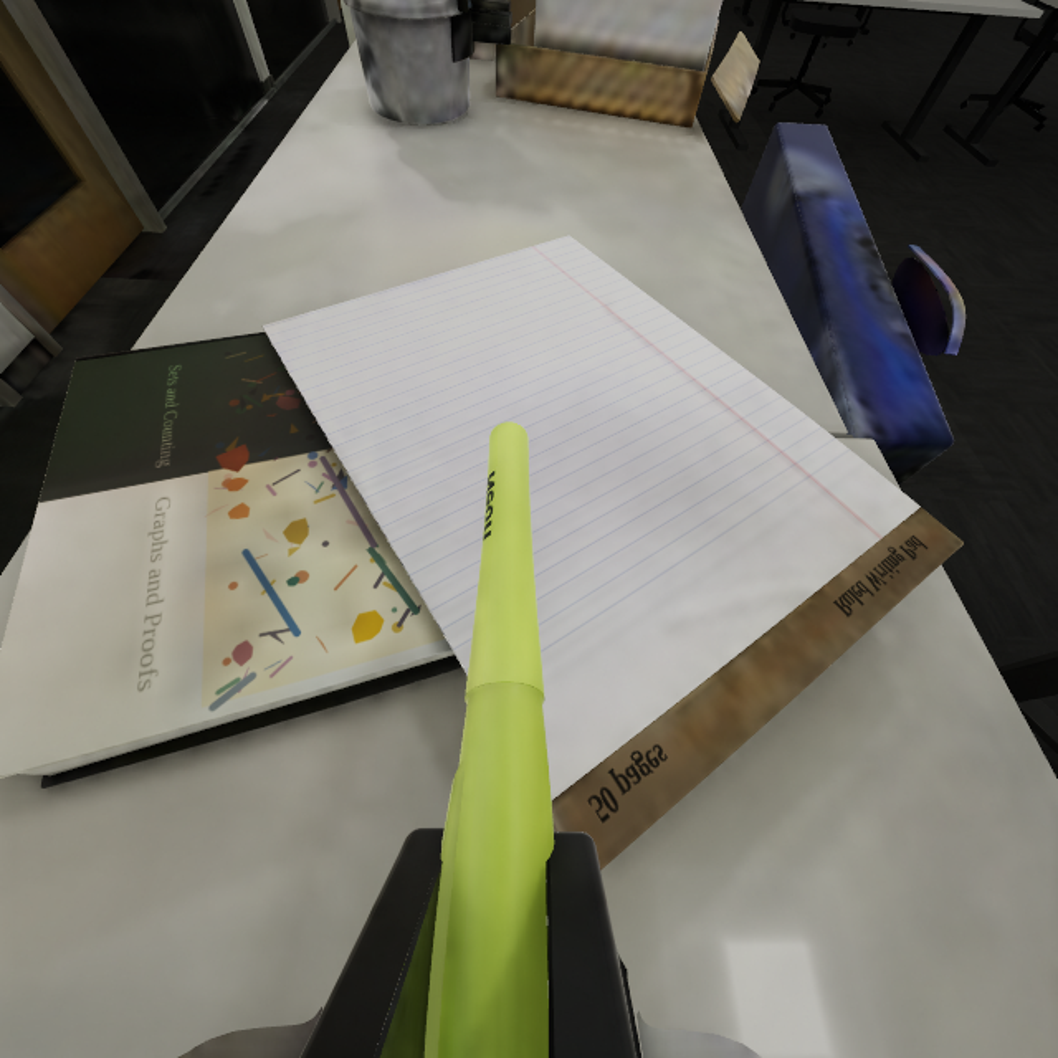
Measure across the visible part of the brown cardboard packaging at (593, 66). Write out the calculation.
Real size ≈ 24.2 cm
Opposite edges: (496, 60), (707, 74)
Size in pixels = √((707 - 496)² + (74 - 60)²) = 211 px
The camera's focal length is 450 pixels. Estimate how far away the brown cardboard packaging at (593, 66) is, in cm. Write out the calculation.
Distance from the camera = focal length · real size / size in pixels = 450 · 24.2 / 211 = 51.6 cm
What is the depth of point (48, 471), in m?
0.205
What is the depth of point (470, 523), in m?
0.192
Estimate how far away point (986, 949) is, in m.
0.156
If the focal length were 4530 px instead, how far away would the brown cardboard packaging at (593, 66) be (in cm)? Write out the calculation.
Distance from the camera = focal length · real size / size in pixels = 4530 · 24.2 / 211 = 519.6 cm
